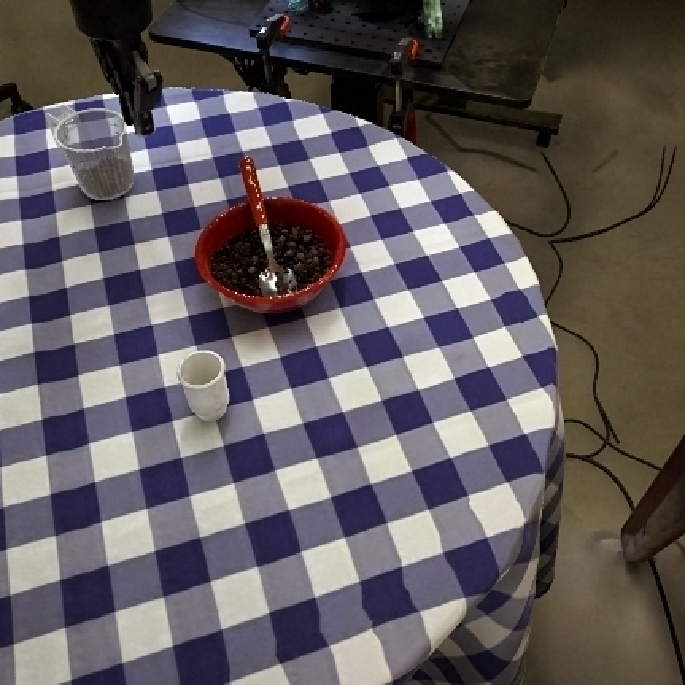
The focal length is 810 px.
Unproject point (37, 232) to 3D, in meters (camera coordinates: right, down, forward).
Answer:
(-0.365, -0.132, 0.994)

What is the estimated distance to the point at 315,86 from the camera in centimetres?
242.9

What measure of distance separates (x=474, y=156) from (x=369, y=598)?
171.1cm

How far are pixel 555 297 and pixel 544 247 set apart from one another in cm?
16.8

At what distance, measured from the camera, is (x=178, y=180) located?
1047 mm

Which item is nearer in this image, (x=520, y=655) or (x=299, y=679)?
(x=299, y=679)

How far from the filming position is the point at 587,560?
1.490 meters

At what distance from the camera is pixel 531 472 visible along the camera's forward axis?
0.771 meters

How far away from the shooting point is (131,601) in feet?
2.332

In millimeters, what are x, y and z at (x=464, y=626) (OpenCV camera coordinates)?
(130, 301, 864)

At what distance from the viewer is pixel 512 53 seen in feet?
3.934

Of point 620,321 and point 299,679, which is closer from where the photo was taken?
point 299,679

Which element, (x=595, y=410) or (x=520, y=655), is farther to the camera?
(x=595, y=410)

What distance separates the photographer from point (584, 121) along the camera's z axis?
2.297 metres

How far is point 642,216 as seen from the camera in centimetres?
204.6

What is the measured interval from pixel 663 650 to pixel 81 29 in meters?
1.301

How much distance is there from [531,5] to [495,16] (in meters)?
0.072
